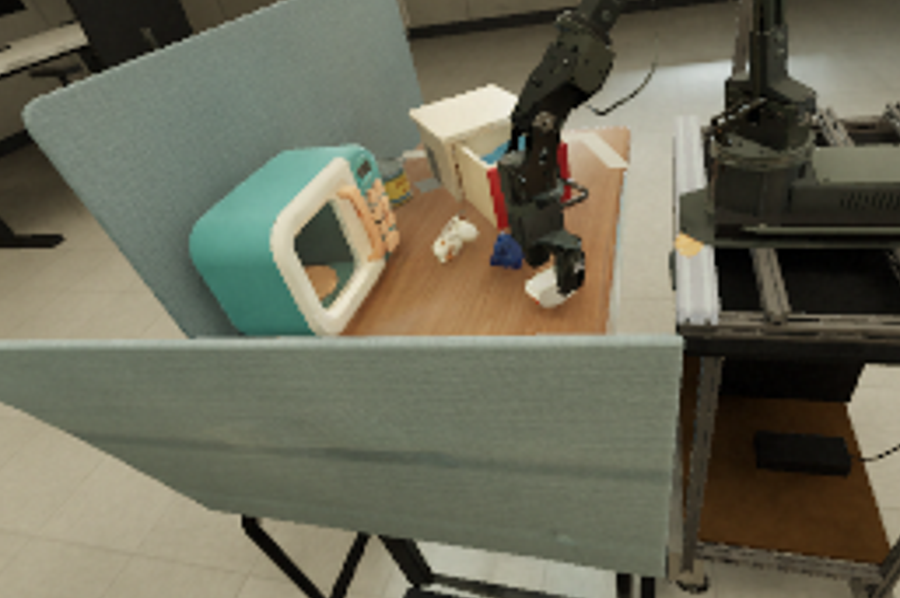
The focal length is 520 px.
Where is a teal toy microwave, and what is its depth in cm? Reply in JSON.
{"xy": [323, 260], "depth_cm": 54.7}
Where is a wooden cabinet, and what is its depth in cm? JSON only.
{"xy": [450, 117], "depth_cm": 75.8}
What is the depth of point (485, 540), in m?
0.598
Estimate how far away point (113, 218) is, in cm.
44.8
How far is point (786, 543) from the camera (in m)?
0.809
